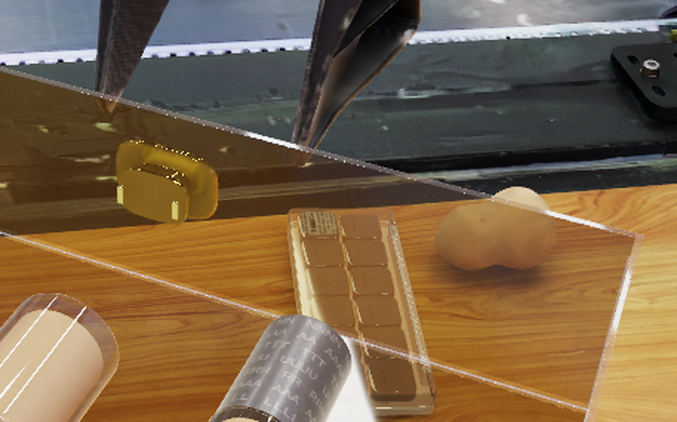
the surface at (655, 91) z-depth: 29.4 in
the surface at (297, 409) z-depth: 14.7 in
range to the surface at (579, 31): 32.2 in
extra depth of the surface at (670, 236) over the surface at (417, 22): 6.8 in
depth of the surface at (513, 91): 29.8 in
depth of the surface at (301, 46): 30.6 in
the surface at (417, 22) / the surface at (513, 91) distance: 11.1 in
